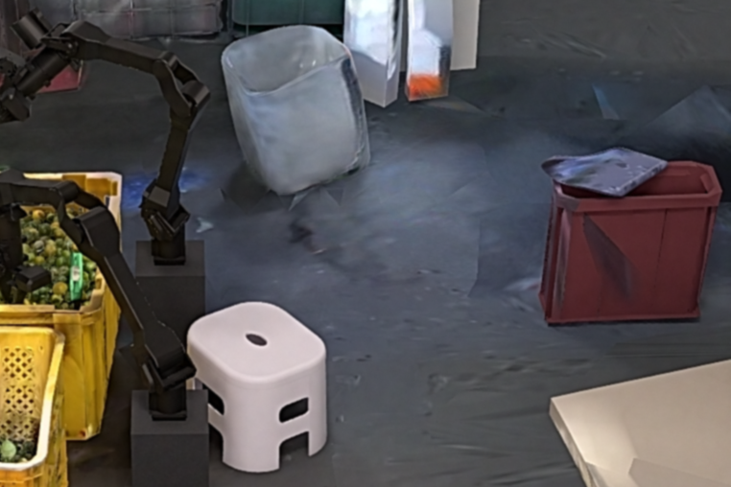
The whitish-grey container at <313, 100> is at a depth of 4.79 m.
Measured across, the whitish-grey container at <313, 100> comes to 0.32 m.
